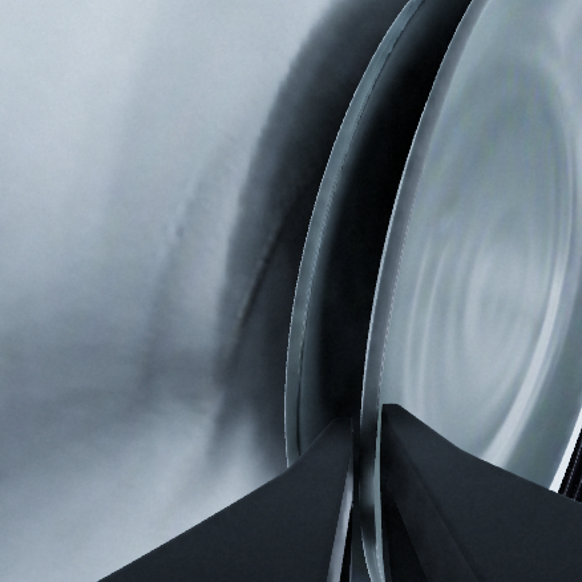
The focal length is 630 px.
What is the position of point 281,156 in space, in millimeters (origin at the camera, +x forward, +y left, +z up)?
(114, 2, 25)

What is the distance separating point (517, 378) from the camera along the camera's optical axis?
0.649 feet

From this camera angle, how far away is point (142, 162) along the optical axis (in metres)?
0.09

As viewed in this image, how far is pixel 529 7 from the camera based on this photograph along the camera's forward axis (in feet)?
0.44

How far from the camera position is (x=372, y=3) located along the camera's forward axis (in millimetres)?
122

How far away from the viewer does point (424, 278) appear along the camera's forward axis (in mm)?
128

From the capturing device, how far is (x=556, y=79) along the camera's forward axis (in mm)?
169

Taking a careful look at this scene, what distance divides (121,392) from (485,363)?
0.357 ft

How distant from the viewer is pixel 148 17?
8.6 cm

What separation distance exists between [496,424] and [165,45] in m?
0.15

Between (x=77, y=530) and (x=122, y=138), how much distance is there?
6.3cm

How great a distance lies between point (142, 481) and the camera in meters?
0.11

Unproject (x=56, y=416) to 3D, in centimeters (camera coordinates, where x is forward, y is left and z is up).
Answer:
(9.1, 3.6, -1.9)

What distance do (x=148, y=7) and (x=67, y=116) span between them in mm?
21

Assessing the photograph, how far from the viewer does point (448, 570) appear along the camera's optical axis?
0.05 meters

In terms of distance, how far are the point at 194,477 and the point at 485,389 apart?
0.312ft

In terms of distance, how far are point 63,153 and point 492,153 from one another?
0.10 m

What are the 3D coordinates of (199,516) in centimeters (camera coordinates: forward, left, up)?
(11.9, 1.8, -4.4)
